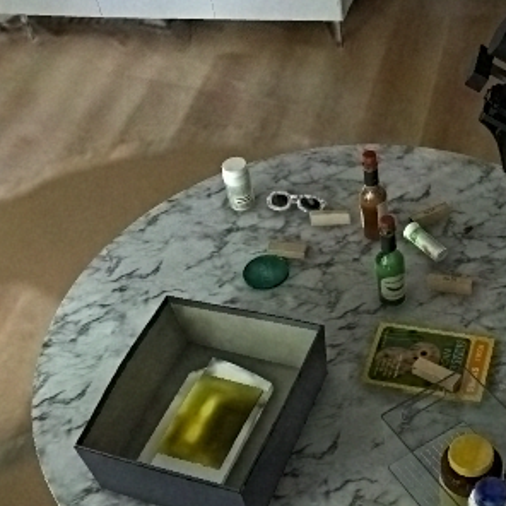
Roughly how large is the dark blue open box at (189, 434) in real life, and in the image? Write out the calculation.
True size ≈ 33.1 cm
Opposite edges: (158, 505), (246, 309)
Size in pixels = √((246 - 158)² + (505 - 309)²) = 215 px
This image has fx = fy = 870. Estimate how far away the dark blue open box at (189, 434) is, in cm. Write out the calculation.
Depth = focal length × true size / size in pixels = 870 × 33.1 / 215 = 133.9 cm
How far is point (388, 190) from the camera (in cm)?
168.4
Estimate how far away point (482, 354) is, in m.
1.372
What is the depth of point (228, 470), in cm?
128.6
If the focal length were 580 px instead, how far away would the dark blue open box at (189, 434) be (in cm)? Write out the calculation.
Depth = focal length × true size / size in pixels = 580 × 33.1 / 215 = 89.3 cm
